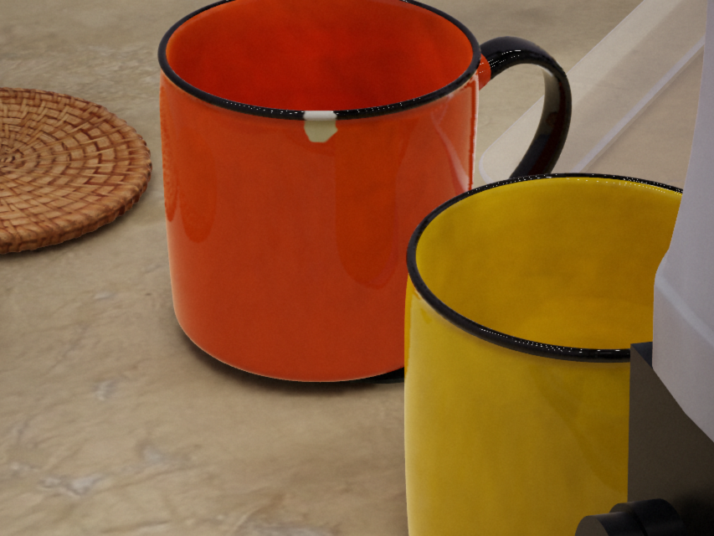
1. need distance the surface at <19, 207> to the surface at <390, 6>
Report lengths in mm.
140
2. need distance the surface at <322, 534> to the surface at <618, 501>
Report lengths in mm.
100
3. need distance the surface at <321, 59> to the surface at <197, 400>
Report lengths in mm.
113
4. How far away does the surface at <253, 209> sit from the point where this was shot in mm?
693
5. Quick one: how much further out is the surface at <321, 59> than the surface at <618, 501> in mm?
166
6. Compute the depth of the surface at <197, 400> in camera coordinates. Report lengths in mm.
719
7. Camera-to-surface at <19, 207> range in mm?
802
